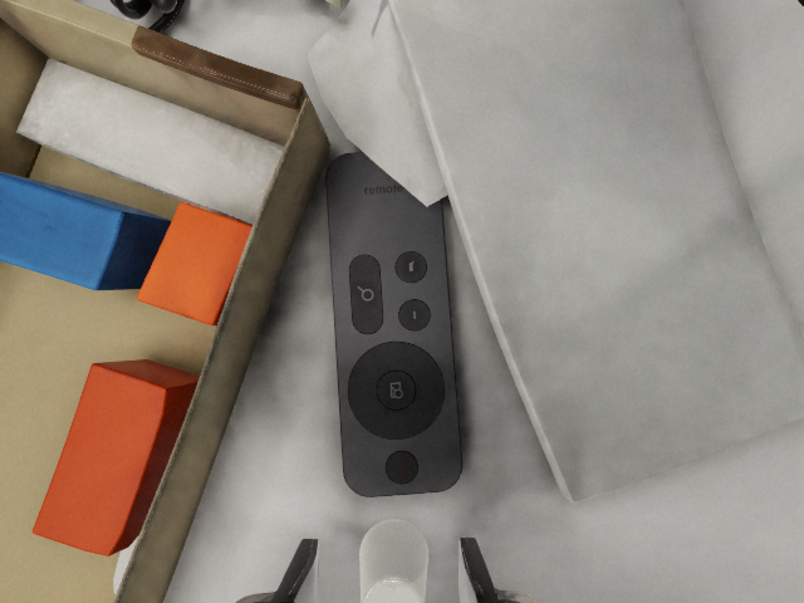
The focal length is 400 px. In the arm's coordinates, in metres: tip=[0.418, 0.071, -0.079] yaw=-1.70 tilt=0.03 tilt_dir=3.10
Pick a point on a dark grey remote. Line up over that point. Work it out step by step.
Dark grey remote: at (401, 327)
Spot straight below the gripper: (390, 534)
Offset right in the picture: about 0.004 m
Offset up in the picture: about 0.085 m
Picture right, in the arm's axes = (cos(yaw), sin(yaw)) = (cos(-1.70), sin(-1.70)) = (-0.129, -0.992)
Picture up, in the arm's axes = (-sin(yaw), cos(yaw)) = (0.992, -0.129)
Move = offset right * picture right + offset up * picture up = 0.004 * (-0.129, -0.992) + 0.085 * (0.992, -0.129) = (0.084, -0.015) m
Target = tip + move = (0.418, 0.071) + (0.084, -0.015) = (0.502, 0.056) m
Distance to move = sqrt(0.084^2 + (-0.015)^2) = 0.085 m
Lined up already (within 0.02 m)? 0.085 >= 0.02, so no
